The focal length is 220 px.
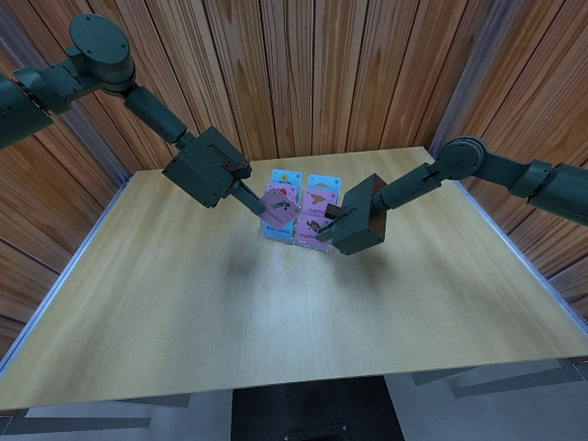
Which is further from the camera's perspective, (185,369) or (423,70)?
(423,70)

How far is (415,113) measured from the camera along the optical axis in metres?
0.764

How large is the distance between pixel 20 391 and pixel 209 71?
2.632 ft

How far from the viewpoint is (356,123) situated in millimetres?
774

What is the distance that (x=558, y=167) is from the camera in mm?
285

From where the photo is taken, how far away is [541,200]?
278 mm

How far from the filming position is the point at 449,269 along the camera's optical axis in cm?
51.8

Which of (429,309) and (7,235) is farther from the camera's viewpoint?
(7,235)

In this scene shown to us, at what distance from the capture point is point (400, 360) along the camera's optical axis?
1.334ft

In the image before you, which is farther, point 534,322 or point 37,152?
point 37,152

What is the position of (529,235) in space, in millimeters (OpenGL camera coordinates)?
(599, -38, -568)

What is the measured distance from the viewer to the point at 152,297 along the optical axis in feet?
1.687

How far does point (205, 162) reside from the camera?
0.363 m

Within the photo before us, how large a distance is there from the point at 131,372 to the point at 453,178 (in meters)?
0.638

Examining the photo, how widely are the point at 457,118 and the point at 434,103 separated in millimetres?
99

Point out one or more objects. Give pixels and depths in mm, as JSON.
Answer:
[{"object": "pink carrot flash card", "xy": [316, 207], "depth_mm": 557}, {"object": "pink cucumber flash card", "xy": [274, 210], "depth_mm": 462}, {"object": "sunflower flash card", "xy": [287, 179], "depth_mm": 573}, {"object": "blue flash card", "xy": [326, 182], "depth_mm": 548}, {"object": "clear card holder", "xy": [295, 229], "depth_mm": 578}]

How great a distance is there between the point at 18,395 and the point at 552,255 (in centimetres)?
113.3

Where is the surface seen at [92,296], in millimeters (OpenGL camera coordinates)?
(-472, -177, -524)
